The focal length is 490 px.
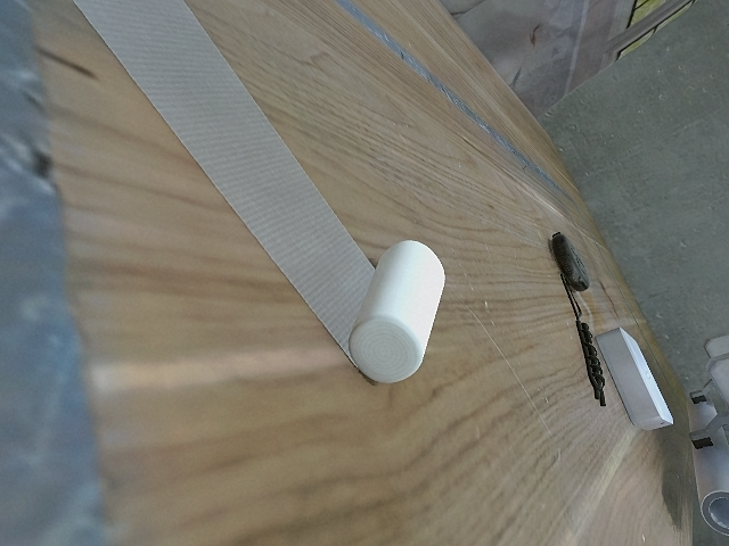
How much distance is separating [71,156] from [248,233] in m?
0.052

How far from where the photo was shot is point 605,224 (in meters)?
1.192

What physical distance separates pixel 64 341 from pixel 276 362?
0.180ft

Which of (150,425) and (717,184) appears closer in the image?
(150,425)

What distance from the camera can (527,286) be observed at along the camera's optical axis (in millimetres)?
399

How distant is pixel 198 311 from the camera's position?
0.404 feet

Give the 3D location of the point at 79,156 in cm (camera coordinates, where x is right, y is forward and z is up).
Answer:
(-6.7, 11.5, 2.7)

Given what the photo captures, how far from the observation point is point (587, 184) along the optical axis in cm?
122.2

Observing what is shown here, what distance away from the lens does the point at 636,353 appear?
52.2 cm

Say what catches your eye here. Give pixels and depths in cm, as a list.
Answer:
- black stopwatch [564,259]: 52.9 cm
- white box [630,367]: 49.7 cm
- light grey strip [320,266]: 17.3 cm

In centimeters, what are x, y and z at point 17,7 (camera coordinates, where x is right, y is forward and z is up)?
(-8.4, 12.0, 6.5)

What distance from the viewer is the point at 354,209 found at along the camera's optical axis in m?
0.215

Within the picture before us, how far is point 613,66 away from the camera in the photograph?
1210mm

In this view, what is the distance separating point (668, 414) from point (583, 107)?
3.131ft

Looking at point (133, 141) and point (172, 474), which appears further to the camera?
point (133, 141)

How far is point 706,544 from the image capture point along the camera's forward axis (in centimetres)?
103.7

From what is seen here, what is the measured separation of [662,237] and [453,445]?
1142 millimetres

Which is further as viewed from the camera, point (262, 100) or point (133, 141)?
point (262, 100)
